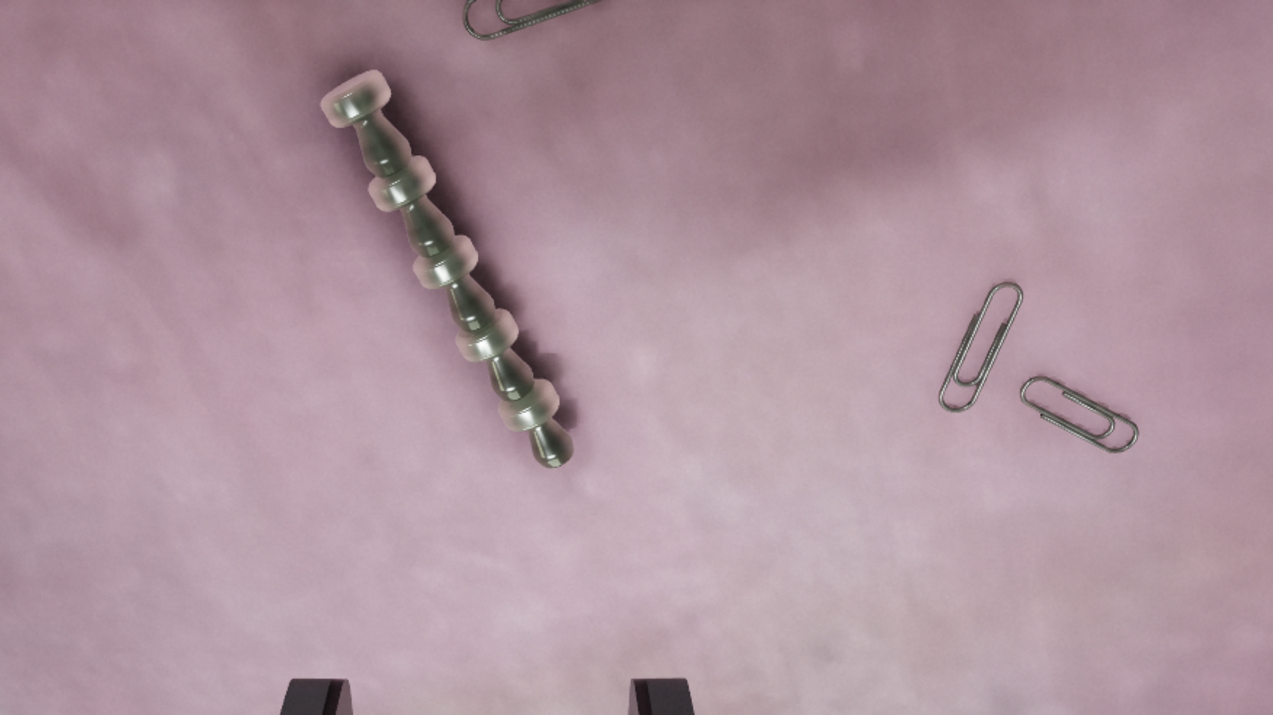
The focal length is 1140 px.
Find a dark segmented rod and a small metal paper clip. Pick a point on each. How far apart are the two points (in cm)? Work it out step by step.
Dark segmented rod: at (446, 256), depth ≈ 19.9 cm
Small metal paper clip: at (968, 340), depth ≈ 21.7 cm
Gap in the image plane ≈ 9.9 cm
Depth gap = 21.7 - 19.9 = 1.8 cm
Total distance = sqrt(gap in the image plane^2 + depth gap^2) = sqrt(9.9^2 + 1.8^2) = 10.1 cm
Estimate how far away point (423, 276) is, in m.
0.201
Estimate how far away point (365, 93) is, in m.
0.184
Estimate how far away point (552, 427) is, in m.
0.218
